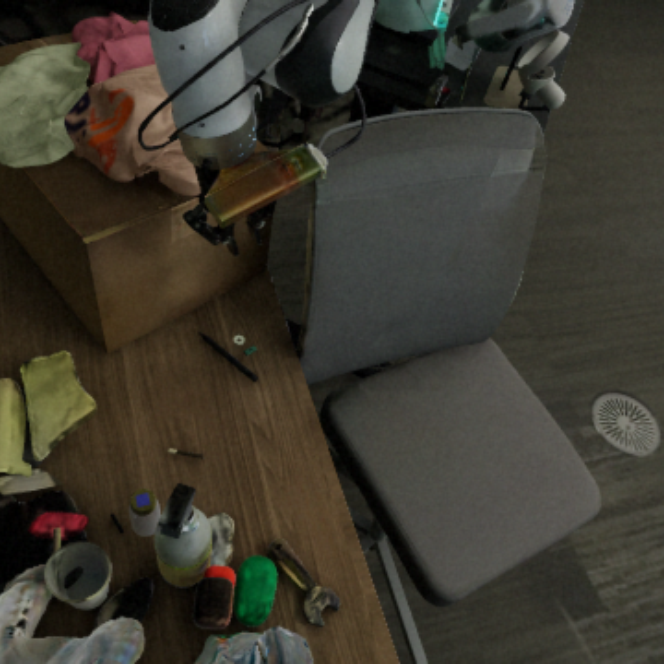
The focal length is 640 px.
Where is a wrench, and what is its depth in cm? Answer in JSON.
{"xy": [281, 557], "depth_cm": 89.2}
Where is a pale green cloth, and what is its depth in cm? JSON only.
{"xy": [21, 124], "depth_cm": 92.2}
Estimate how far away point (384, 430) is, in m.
1.196
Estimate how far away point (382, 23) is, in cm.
122.4
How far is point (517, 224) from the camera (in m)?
1.126
